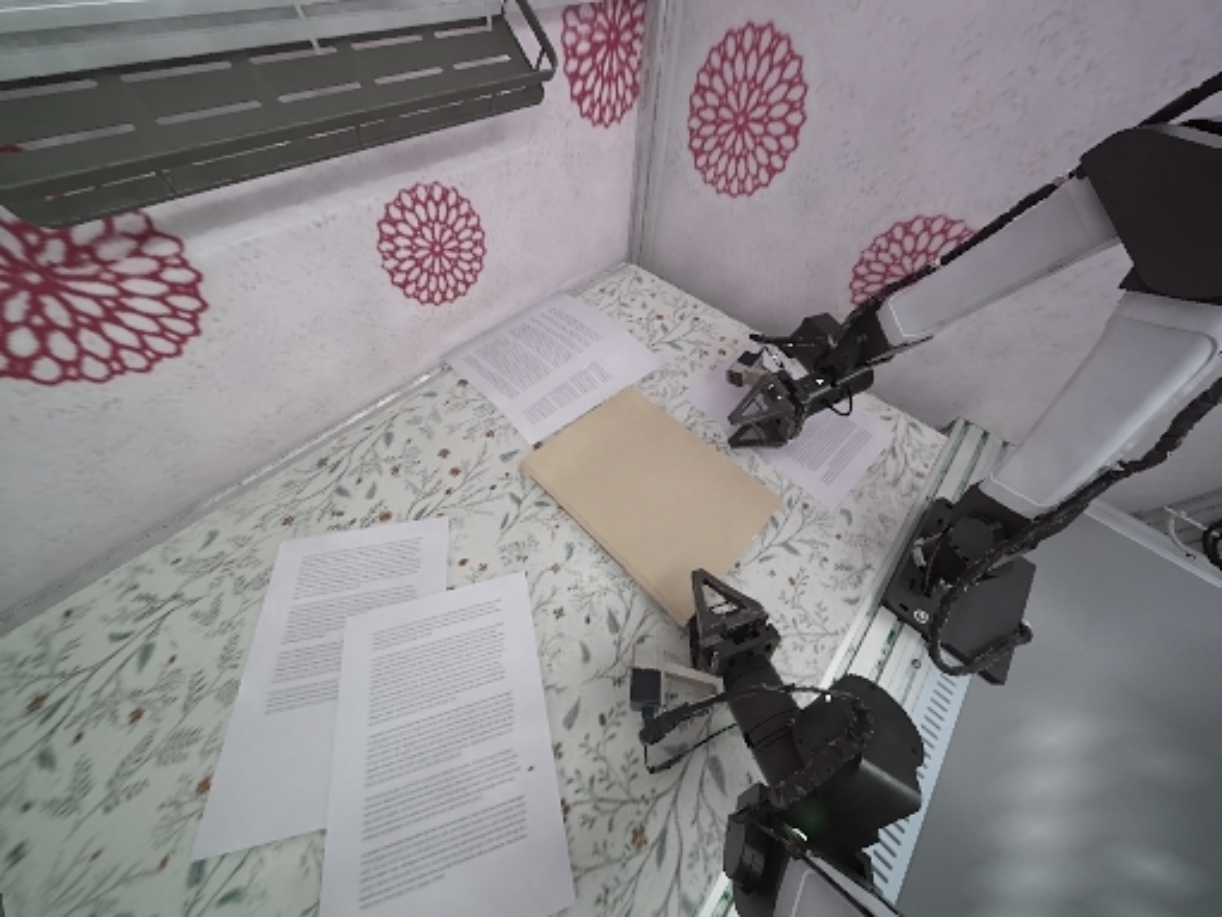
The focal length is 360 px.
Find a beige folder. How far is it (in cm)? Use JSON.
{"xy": [614, 474], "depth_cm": 53.4}
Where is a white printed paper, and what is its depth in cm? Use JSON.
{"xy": [554, 330], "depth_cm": 70.9}
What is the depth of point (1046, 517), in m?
0.326
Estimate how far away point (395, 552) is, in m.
0.471
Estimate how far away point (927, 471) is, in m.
0.572
